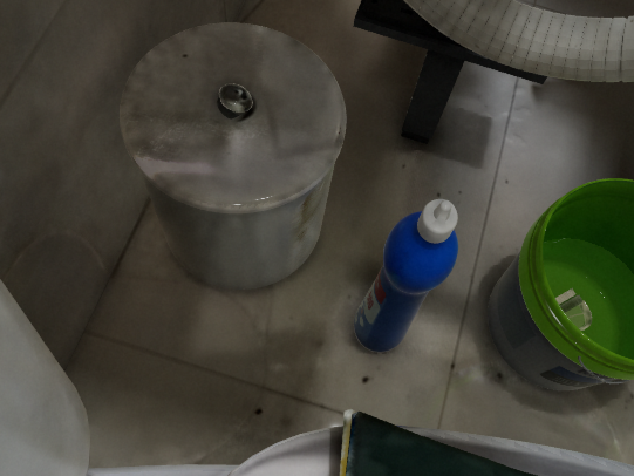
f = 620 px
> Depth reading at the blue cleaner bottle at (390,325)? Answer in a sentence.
Relative to the camera, the blue cleaner bottle at (390,325) sits at a depth of 642 millimeters.
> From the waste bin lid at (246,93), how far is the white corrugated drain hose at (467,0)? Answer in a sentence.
As the crow flies, the waste bin lid at (246,93) to the white corrugated drain hose at (467,0) is 243 millimeters.
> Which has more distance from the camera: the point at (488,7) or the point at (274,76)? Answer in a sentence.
Ranking the point at (274,76) and the point at (488,7) by depth, the farther comes out as the point at (274,76).
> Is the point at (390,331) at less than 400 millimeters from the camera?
No
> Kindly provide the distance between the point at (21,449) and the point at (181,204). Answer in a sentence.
The vector from the point at (21,449) to the point at (181,204) has a length of 394 millimeters.
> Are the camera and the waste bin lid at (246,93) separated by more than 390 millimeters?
Yes
